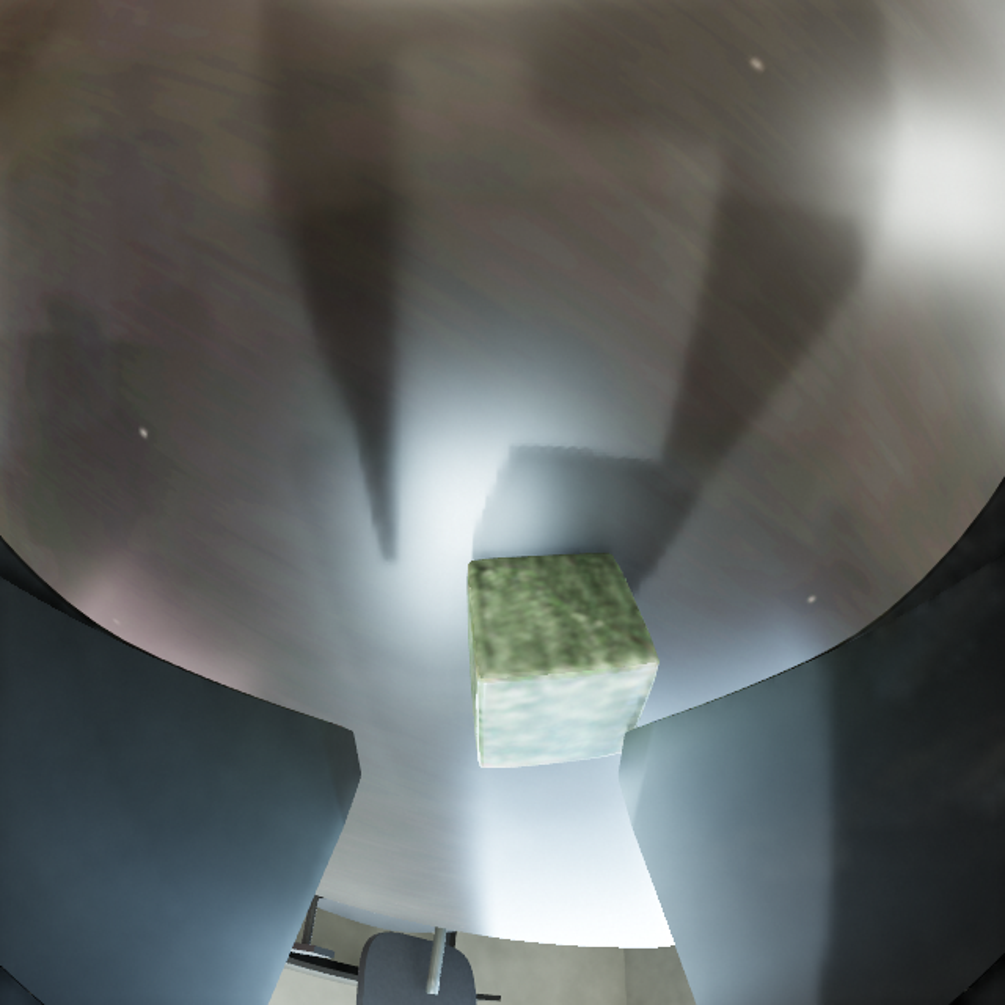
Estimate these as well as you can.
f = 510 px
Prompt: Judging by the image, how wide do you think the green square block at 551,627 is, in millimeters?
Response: Best guess: 29 mm.

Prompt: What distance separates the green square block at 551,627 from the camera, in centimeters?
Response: Maybe 8.0 cm.

